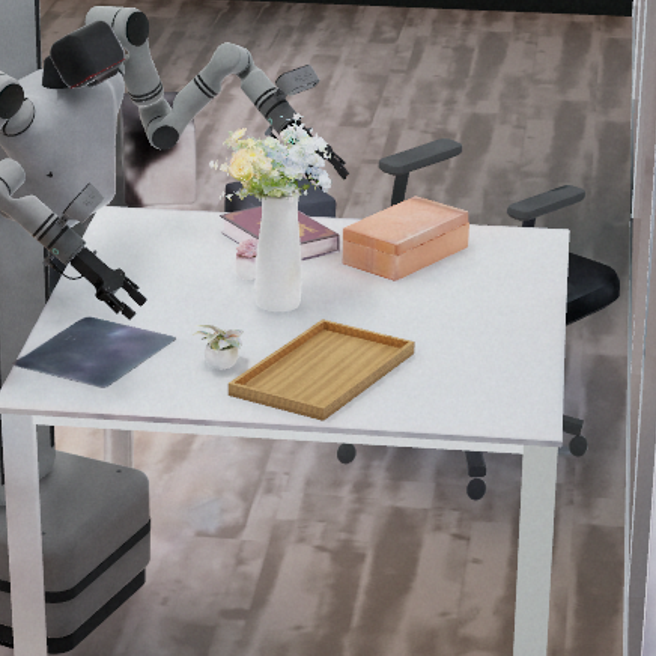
distance camera to the wooden tray at <304, 406>	434 centimetres
distance camera to the white vase	475 centimetres
distance camera to the small potted plant at <224, 345>	449 centimetres
